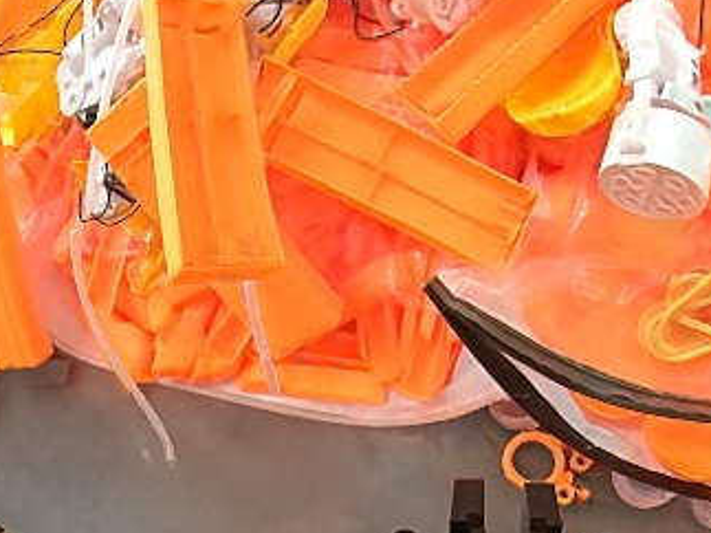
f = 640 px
**Give the two-axis move, ignoring depth, that centers the gripper on the loop clips @ 679,311. [millimetres]**
Right: 56 mm and up: 40 mm.

**How far would the fingers have to move in a straight line to touch the orange plastic ring @ 573,485? [millimetres]**
72 mm.

**As viewed from the wrist camera, by how much is the surface at 221,49 above or below the gripper's line? [millimetres]**
Up: 121 mm.

